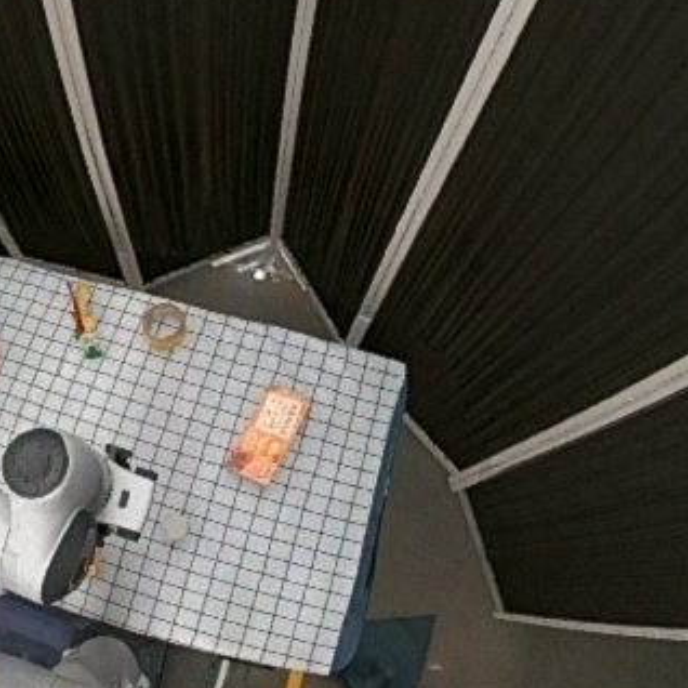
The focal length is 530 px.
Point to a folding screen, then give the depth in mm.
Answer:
(48, 46), 895 mm

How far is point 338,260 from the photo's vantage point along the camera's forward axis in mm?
1662

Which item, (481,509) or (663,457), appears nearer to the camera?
(663,457)

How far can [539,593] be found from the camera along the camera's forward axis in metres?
1.407

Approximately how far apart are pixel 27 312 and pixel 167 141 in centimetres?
59.2

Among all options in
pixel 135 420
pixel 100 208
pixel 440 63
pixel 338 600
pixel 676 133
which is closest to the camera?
pixel 676 133

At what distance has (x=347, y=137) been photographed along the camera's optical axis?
1294mm

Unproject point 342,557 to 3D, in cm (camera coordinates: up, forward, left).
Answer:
(-43.8, 102.6, 0.0)

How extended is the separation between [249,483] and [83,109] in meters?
0.950

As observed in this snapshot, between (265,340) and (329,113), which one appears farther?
(329,113)

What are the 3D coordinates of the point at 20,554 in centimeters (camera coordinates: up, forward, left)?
(-19.2, 39.9, 30.2)

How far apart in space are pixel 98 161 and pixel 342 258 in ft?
2.568

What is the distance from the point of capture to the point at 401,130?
3.552 feet

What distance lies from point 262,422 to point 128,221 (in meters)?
0.865

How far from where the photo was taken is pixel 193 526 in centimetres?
99.5

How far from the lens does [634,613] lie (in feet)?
3.292

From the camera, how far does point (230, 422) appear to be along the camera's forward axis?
43.18 inches

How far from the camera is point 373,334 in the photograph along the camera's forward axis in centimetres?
170.1
